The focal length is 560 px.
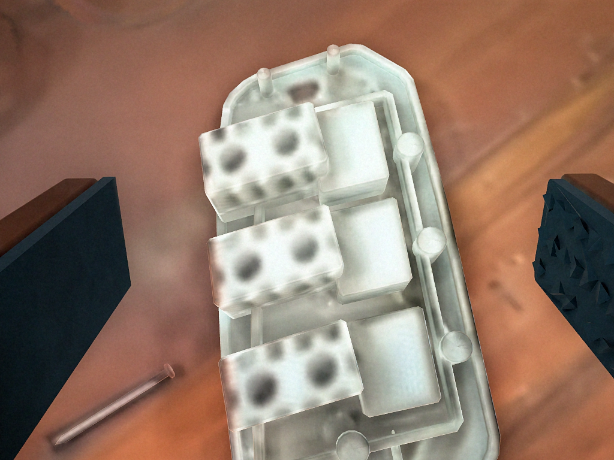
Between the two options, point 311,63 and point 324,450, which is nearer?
point 324,450

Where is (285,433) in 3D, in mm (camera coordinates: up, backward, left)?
(-37, -102, 4)

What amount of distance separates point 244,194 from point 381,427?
0.049 m

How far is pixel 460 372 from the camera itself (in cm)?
10.8

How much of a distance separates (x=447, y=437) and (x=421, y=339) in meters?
0.022

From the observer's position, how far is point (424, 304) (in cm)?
10.8

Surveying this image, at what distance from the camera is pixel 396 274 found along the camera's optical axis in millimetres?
100

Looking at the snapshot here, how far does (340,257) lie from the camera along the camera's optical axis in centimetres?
9.5

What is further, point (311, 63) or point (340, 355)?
point (311, 63)

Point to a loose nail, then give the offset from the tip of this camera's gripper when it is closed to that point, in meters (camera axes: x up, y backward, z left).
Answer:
(68, 436), offset (-0.043, -0.021, 0.053)

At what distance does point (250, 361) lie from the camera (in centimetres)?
9.0

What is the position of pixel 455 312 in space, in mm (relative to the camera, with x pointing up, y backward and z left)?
(-16, -111, -29)

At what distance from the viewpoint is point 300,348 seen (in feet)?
0.297

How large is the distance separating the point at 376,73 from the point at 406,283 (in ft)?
0.171

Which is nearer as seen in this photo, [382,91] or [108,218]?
[108,218]

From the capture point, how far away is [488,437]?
0.342ft

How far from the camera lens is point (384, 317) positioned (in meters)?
0.098

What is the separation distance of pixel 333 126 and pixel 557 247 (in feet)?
0.152

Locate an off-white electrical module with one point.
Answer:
[295,279]
